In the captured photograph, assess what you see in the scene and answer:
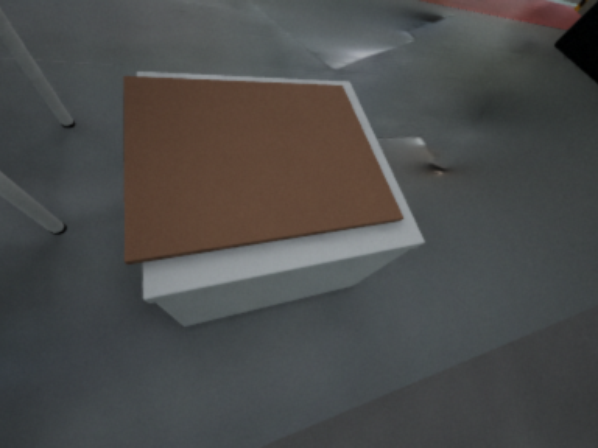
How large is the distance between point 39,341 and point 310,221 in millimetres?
835

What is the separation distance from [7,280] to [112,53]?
3.642 ft

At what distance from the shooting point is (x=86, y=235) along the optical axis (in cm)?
92.5

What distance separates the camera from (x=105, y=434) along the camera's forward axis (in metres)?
0.71

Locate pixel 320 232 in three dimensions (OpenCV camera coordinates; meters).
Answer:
(0.049, 0.019, 0.594)

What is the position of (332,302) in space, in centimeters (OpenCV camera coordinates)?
(13.1, 29.6, 100.5)

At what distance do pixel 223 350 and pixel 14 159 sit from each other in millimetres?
1001

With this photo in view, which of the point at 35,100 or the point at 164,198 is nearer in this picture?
the point at 164,198

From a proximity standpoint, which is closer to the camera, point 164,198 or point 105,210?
point 164,198

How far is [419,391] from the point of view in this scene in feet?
3.05

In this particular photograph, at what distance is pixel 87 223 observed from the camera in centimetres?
94.4

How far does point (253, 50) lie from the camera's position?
1591mm

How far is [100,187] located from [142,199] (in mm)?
643

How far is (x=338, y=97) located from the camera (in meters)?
0.82

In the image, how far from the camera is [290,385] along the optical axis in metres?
0.85

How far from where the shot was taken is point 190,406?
0.78 m

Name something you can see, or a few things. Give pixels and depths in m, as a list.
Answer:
- brown board [207, 168]: 0.598 m
- white box [320, 255]: 0.583 m

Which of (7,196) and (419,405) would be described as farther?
(419,405)
